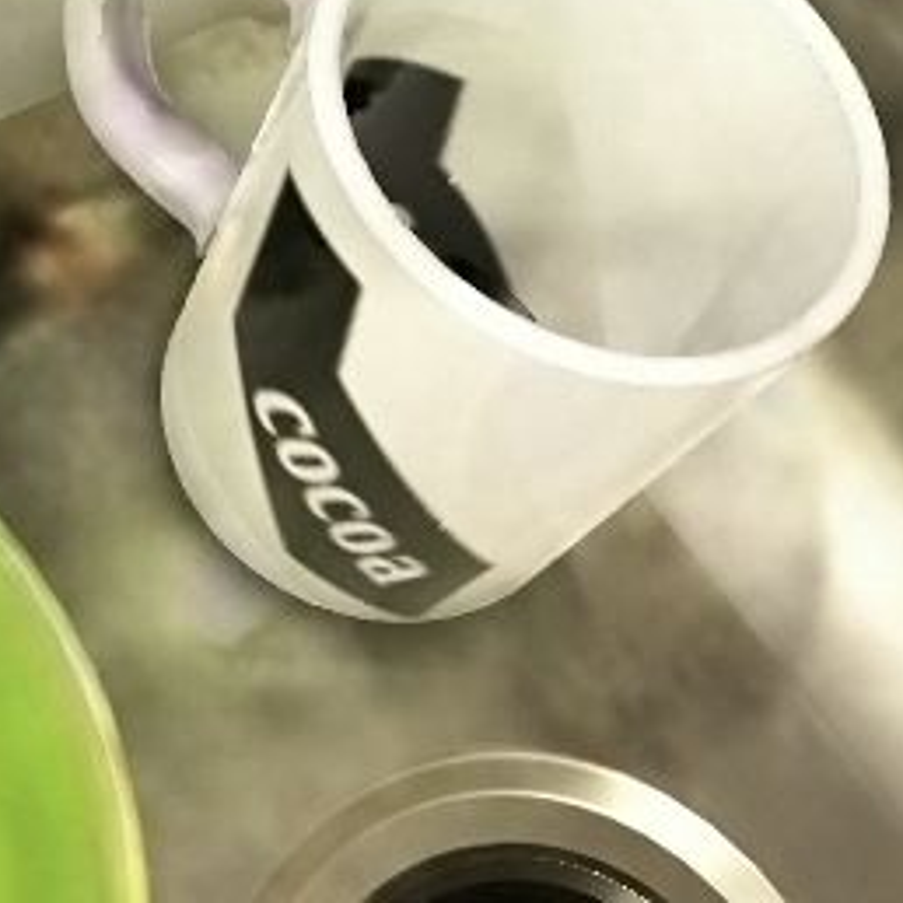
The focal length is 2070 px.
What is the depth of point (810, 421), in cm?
39.3
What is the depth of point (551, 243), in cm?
38.0
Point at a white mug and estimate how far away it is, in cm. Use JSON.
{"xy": [397, 435], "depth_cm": 29.9}
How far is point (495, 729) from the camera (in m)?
0.359
